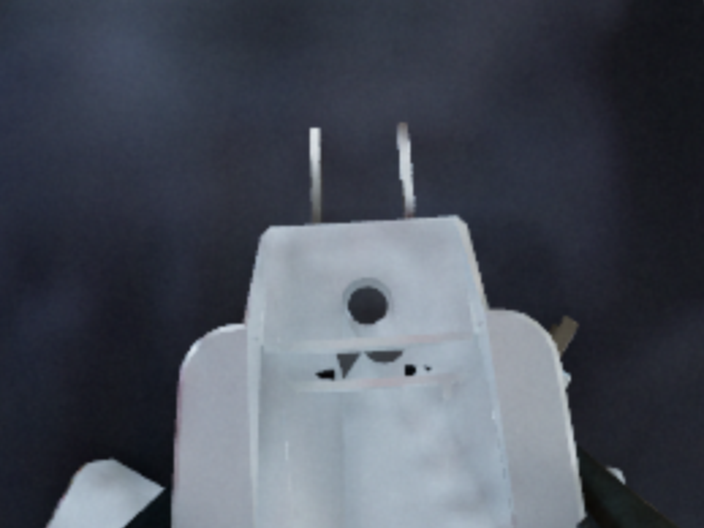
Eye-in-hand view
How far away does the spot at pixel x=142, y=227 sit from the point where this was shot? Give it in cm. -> Close to 23.1 centimetres.
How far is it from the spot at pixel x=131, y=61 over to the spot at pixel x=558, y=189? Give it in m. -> ~0.159 metres
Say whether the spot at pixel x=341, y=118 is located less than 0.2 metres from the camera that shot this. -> nope
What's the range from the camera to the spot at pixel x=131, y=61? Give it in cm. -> Its depth is about 24.3 centimetres.
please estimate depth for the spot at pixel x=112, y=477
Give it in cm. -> The spot at pixel x=112, y=477 sits about 18.2 centimetres away.
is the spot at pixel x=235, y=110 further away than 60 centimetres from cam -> nope
